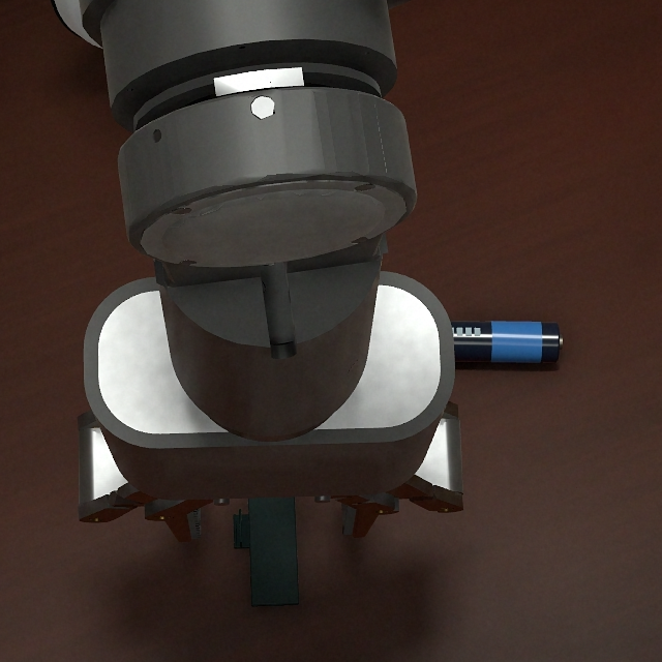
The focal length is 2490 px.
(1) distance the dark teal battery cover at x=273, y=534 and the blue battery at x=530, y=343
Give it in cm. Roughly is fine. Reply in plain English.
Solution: roughly 11 cm
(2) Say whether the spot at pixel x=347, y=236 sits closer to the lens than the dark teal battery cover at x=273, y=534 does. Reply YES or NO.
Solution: YES
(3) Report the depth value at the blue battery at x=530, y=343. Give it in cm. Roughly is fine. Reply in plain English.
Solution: Estimated at 84 cm.
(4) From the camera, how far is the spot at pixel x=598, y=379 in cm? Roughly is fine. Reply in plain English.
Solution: Maybe 85 cm.
